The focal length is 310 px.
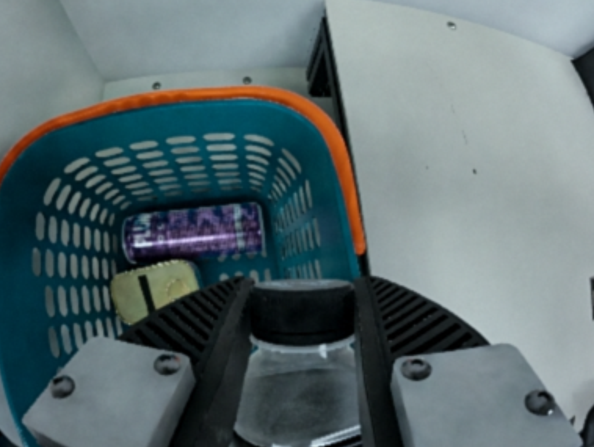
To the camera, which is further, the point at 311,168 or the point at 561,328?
the point at 561,328

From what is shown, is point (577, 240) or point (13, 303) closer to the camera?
point (13, 303)

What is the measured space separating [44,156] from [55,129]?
1.02 inches

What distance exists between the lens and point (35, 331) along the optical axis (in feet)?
0.583

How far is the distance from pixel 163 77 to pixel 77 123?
0.833ft

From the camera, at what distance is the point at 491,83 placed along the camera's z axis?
11.91 inches

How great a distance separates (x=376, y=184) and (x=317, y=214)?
0.222 feet

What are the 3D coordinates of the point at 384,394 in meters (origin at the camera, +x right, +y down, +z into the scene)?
(0.019, 0.039, 0.063)

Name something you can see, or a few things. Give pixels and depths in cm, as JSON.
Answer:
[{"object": "purple can", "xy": [246, 225], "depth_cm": 32.4}, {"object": "teal basket", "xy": [204, 109], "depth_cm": 20.9}]

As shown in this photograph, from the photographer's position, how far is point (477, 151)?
27.9 cm

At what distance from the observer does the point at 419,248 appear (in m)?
0.252

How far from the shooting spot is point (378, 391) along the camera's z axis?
6.4 cm

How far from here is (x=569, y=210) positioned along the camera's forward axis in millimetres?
289

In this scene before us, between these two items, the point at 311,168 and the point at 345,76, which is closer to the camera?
the point at 311,168

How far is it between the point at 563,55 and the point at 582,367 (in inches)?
20.31

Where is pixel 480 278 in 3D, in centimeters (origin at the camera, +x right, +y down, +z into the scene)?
(16.8, 5.4, 25.5)

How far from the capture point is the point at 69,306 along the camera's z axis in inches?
9.08

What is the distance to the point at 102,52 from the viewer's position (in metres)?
0.323
